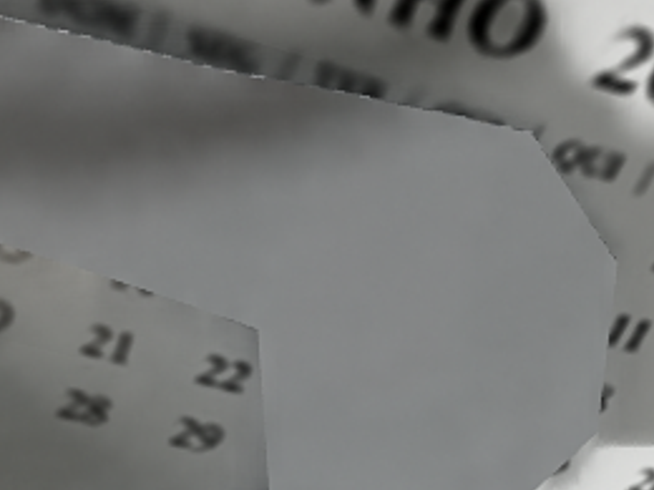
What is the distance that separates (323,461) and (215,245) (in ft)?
0.07

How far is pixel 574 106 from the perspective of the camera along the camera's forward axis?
130 mm

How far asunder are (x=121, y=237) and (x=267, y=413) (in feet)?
0.07

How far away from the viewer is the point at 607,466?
15.0cm

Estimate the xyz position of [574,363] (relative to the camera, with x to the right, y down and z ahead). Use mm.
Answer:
(19, 9, 141)

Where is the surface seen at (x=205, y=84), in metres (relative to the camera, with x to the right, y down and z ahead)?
(-0.008, -0.011, 0.124)

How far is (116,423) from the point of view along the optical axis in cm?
14.5

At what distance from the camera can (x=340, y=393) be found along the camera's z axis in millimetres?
141

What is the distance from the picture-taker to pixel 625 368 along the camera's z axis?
5.68 inches

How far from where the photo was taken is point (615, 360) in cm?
14.4

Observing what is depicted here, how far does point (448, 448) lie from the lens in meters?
0.14

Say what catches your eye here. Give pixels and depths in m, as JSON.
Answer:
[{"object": "white paper offcut", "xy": [426, 219], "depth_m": 0.133}]

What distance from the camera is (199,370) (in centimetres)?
14.2

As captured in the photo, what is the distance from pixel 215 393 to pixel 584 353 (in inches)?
1.13
